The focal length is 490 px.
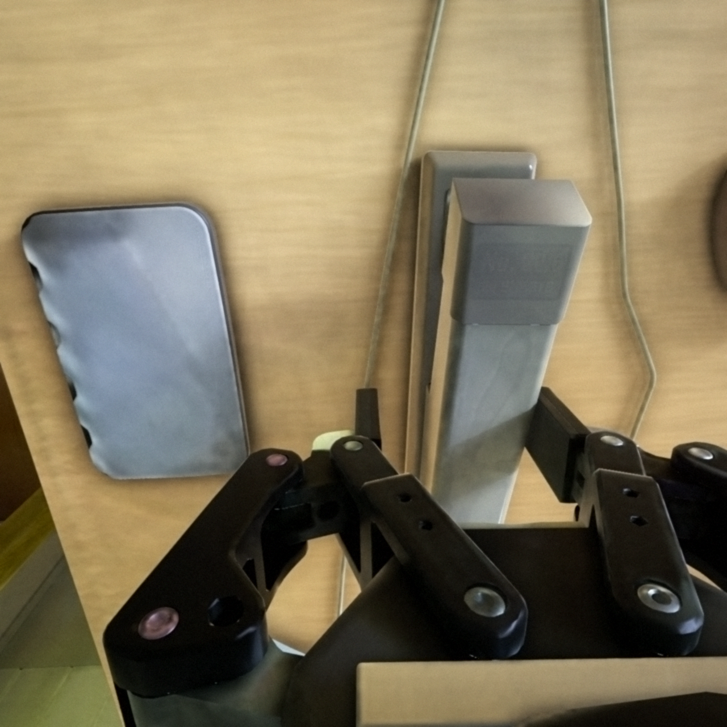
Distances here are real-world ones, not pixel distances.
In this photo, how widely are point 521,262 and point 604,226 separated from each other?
0.079 m

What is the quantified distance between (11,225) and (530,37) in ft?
0.628

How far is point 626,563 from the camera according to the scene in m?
0.078

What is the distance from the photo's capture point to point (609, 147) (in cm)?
17.2

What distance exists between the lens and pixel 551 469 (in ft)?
0.475

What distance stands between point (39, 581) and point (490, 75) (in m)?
1.149

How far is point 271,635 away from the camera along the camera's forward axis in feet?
0.838

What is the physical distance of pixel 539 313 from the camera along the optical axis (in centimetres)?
13.3

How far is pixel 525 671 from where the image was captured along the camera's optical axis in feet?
0.205

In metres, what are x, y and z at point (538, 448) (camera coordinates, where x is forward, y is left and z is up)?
(0.155, -0.055, -0.027)

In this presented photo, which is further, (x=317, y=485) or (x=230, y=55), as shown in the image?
(x=230, y=55)

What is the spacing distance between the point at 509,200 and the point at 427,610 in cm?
9.8

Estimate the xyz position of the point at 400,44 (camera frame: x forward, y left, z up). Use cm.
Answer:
(15.9, -1.2, 10.4)

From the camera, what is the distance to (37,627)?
2.863 ft

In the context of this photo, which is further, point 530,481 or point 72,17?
point 530,481

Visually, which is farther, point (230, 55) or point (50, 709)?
point (50, 709)

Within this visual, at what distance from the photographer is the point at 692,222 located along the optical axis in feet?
0.596
